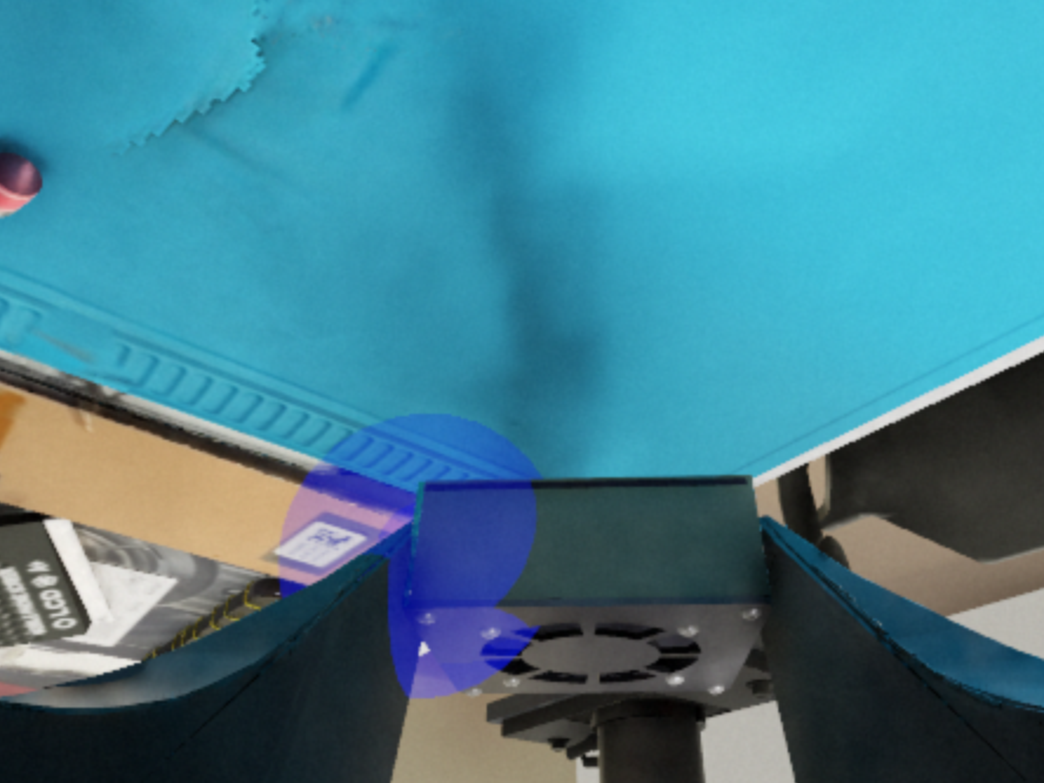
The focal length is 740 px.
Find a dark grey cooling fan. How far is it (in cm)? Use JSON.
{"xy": [610, 551], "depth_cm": 13.1}
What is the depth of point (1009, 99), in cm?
14.0
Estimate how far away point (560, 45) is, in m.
0.13
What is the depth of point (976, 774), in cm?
6.5
